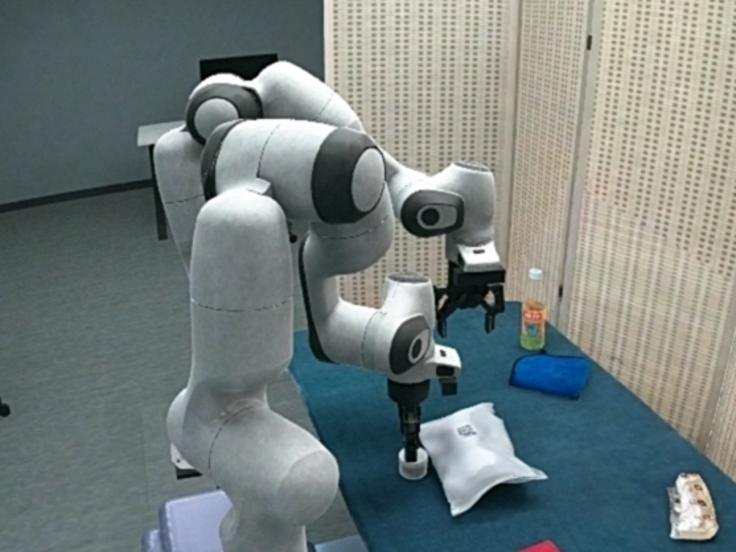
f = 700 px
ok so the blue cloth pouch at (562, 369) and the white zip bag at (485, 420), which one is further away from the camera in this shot the blue cloth pouch
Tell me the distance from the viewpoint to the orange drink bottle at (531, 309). 1.65 m
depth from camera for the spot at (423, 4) 1.93 m
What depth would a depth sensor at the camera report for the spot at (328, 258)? 0.90 m
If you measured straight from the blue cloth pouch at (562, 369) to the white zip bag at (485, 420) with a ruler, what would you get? 0.37 m
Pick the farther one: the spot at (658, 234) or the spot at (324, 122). the spot at (658, 234)
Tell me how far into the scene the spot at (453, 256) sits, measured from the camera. 1.24 m
